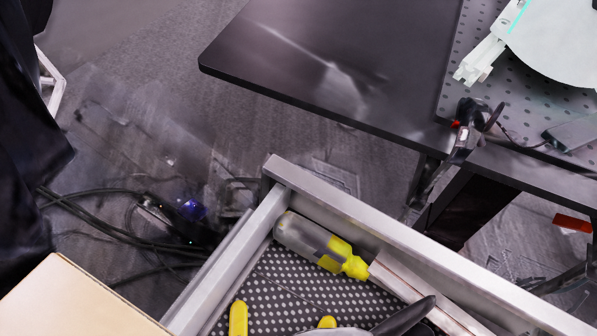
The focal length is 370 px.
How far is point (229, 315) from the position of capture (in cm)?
28.9

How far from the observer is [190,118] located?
1389mm

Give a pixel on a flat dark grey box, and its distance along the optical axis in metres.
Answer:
(586, 132), 0.452 metres

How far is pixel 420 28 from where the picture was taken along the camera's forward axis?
58.1cm

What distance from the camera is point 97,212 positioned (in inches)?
44.74

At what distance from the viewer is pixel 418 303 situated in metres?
0.270

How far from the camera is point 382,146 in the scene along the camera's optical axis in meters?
1.411

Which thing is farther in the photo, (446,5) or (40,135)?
(40,135)

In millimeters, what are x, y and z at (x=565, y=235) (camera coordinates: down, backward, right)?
(230, -1271, 907)

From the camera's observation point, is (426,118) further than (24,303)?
Yes

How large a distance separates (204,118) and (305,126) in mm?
381

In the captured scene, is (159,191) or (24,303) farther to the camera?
(159,191)

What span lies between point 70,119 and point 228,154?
57.5cm

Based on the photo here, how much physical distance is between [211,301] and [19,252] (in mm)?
1051

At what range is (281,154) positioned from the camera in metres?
1.339

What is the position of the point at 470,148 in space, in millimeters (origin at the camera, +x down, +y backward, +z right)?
(-20, -388, 178)

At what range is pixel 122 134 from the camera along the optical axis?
4.305 feet

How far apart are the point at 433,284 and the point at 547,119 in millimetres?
300
